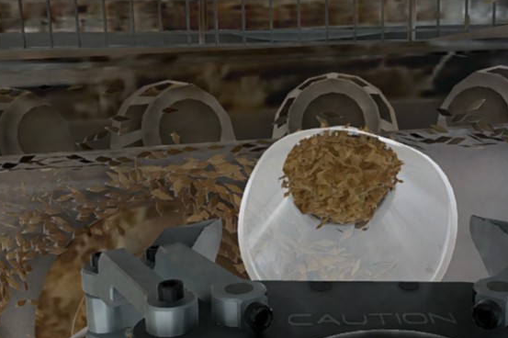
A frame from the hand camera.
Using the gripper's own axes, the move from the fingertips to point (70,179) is 13 cm left, 0 cm up and 6 cm forward.
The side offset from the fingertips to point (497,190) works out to 7 cm right.
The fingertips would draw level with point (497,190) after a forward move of 6 cm.
